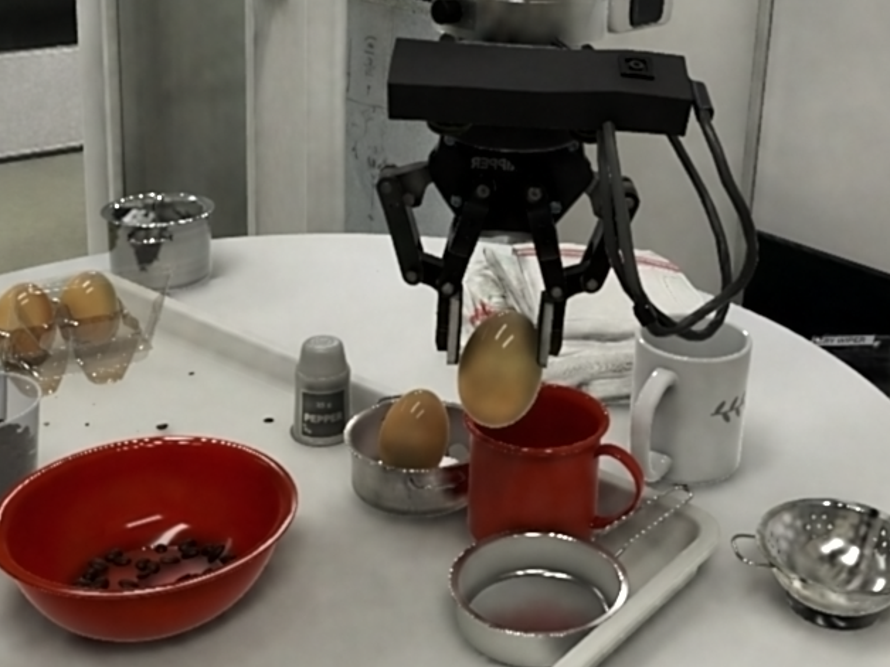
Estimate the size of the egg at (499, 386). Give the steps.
Real size ≈ 6.1 cm
Edges: (499, 311), (499, 427)
Apparent size = 427 - 311 = 116 px
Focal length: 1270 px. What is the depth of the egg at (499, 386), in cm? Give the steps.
Depth = focal length · real size / apparent size = 1270 · 6.1 / 116 = 66.8 cm
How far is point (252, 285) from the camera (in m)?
1.180
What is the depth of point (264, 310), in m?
1.126
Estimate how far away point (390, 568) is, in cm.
75.8
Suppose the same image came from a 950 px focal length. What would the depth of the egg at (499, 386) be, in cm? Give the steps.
Depth = focal length · real size / apparent size = 950 · 6.1 / 116 = 50.0 cm
